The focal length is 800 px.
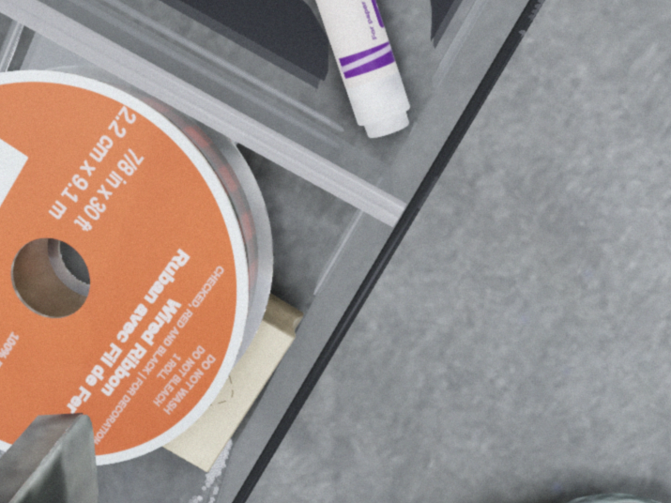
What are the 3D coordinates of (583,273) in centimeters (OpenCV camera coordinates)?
(7.4, 0.7, 23.7)

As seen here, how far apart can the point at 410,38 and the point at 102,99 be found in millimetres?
84

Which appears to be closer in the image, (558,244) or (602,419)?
(558,244)

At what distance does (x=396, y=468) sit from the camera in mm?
260

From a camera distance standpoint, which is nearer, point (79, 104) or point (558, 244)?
point (79, 104)

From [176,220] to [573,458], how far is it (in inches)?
6.00

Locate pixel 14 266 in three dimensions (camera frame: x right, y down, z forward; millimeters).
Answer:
(-81, 4, 208)

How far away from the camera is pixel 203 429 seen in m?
0.236

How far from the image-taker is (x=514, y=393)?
251 mm

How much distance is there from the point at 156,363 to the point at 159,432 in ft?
0.059

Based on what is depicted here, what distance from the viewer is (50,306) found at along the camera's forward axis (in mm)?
214

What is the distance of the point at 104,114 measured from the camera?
18.7 cm

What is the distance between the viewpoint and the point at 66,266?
8.89 inches

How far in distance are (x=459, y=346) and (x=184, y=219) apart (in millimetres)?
103

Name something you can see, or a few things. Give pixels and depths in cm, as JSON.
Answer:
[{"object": "white marker", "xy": [349, 28], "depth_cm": 20.5}]

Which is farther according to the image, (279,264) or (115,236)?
(279,264)

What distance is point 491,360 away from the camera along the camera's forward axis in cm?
25.0

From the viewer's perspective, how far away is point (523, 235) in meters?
0.236
